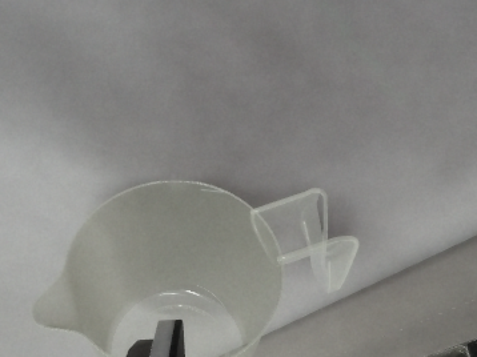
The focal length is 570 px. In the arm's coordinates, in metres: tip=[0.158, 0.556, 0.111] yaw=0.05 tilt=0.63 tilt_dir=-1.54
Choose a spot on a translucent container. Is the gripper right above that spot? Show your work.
Translucent container: at (221, 272)
Where the gripper would land: (299, 143)
Gap right in the picture ≈ -0.030 m
Gap up in the picture ≈ -0.078 m
Picture right, in the arm's axes = (cos(yaw), sin(yaw)) = (cos(0.05), sin(0.05)) = (0.999, 0.050)
Picture up, in the arm's axes = (-sin(yaw), cos(yaw)) = (-0.050, 0.999)
Move = gap right * picture right + gap up * picture up = -0.030 * (0.999, 0.050) + (-0.078) * (-0.050, 0.999) = (-0.026, -0.079) m
Target = tip + move = (0.158, 0.556) + (-0.026, -0.079) = (0.132, 0.477) m
Length of the move = sqrt((-0.026)^2 + (-0.079)^2) = 0.083 m
Lined up (within 0.02 m)? 0.083 >= 0.02, so no
